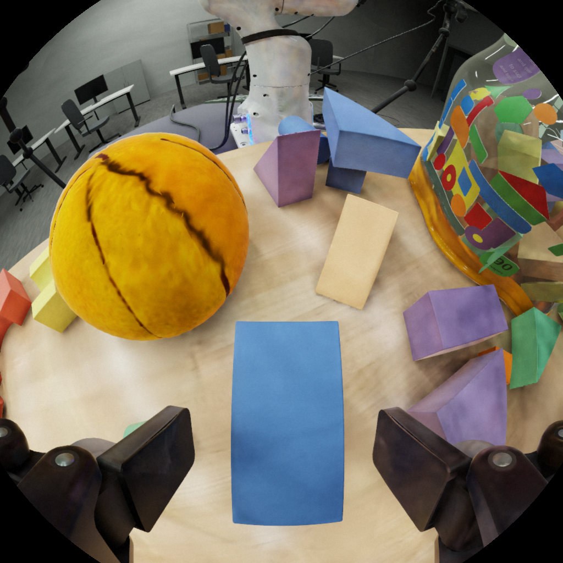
true distance the green block near column 530, row 337 to the orange basketball near column 158, row 275: 28 cm
the green block near column 530, row 337 distance to camera: 11 cm
depth reading for the blue rectangular block near column 270, row 357: 7 cm
depth reading for the purple block near column 275, row 167: 17 cm
